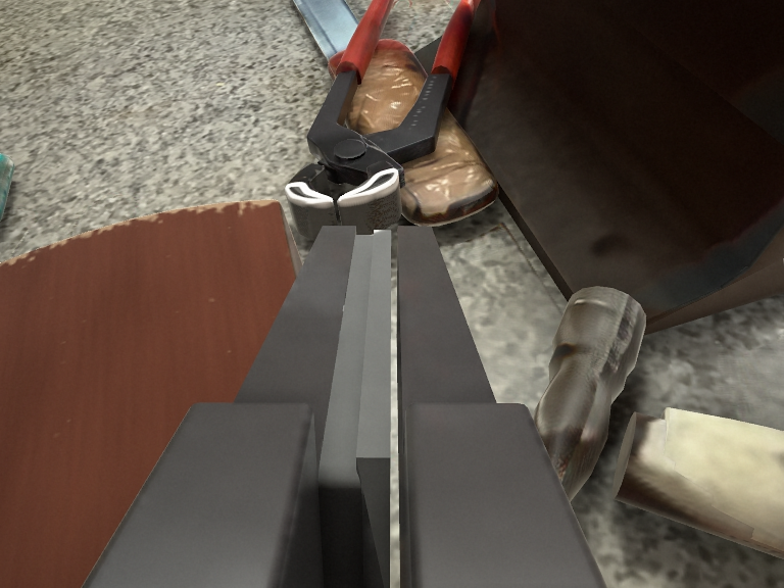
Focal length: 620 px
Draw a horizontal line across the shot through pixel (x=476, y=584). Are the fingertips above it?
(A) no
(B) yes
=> B
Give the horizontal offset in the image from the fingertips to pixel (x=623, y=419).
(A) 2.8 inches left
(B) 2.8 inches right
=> B
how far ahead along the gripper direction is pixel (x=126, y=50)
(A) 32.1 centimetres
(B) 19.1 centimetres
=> A
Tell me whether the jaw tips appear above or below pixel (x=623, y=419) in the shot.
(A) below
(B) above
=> B
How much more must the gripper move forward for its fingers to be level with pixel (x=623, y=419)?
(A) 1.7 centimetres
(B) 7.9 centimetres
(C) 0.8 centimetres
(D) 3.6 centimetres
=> B
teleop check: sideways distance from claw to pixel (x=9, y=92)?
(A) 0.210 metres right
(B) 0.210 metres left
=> B
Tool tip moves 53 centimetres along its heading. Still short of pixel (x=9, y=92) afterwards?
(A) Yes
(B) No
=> B
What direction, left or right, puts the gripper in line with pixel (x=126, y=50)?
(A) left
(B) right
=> A
